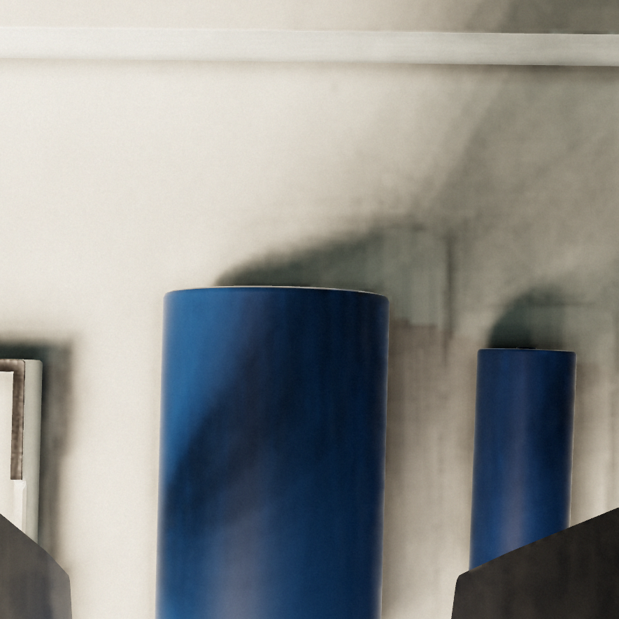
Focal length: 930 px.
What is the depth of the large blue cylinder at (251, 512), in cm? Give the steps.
Physical span ≈ 3.1 cm
Endpoints: (157, 510), (383, 516)
Span in pixels = √((383 − 157)² + (516 − 510)²) = 226 px
Distance = focal length × physical span ÷ span in pixels = 930 × 3.1 ÷ 226 = 12.8 cm
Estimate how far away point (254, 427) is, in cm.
11.9
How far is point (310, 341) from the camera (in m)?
0.12
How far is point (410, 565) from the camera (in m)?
0.15
